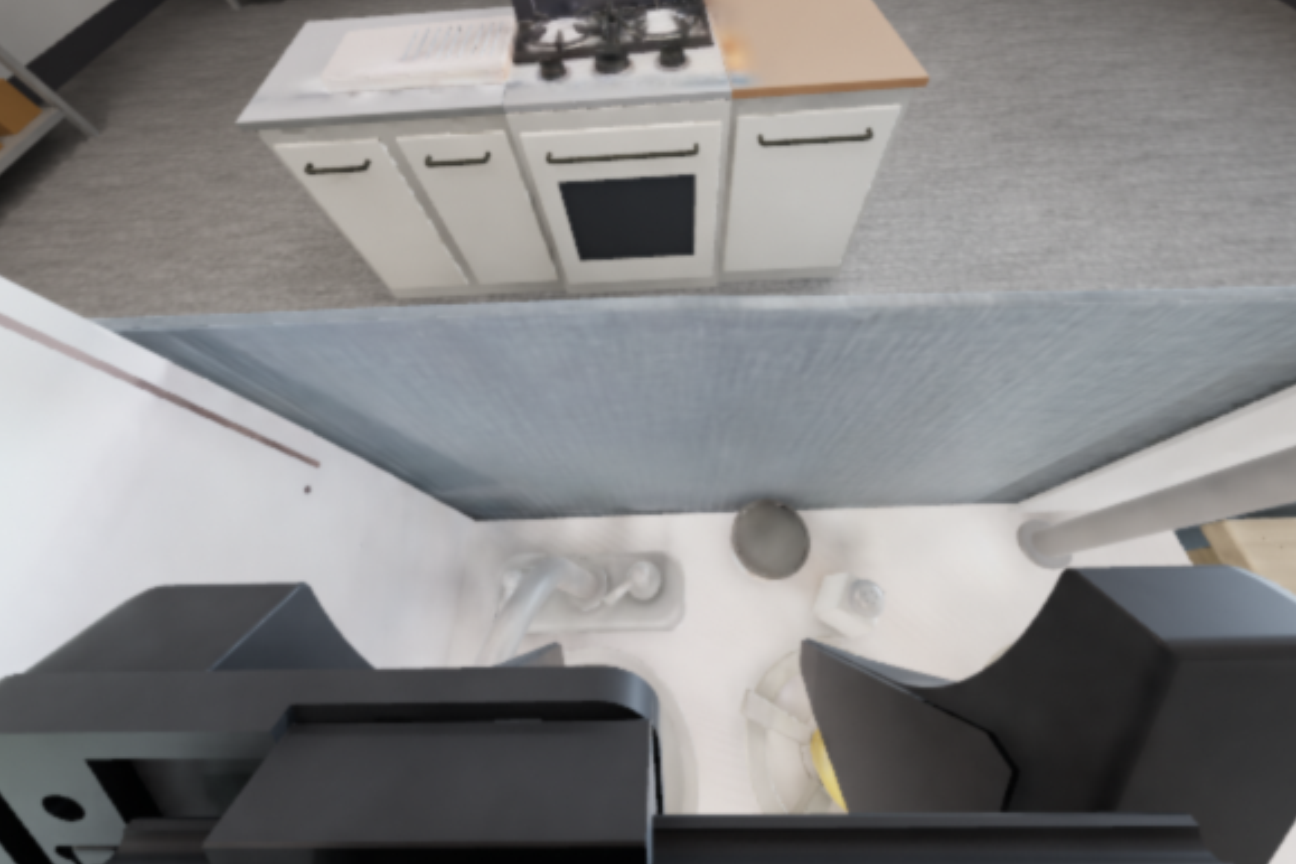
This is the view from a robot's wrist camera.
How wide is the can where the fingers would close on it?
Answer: 65 millimeters
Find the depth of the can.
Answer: 371 millimeters
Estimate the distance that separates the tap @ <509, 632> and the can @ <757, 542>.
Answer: 206 millimeters
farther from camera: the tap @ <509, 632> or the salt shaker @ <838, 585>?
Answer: The salt shaker
